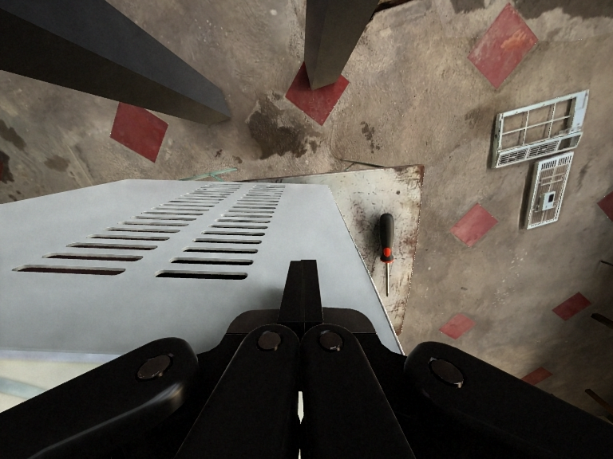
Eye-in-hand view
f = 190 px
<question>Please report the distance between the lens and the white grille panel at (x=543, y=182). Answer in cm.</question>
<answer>116.4 centimetres</answer>
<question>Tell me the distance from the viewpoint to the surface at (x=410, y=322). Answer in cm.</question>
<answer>162.4 centimetres</answer>
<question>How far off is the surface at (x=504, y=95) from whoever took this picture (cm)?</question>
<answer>100.8 centimetres</answer>
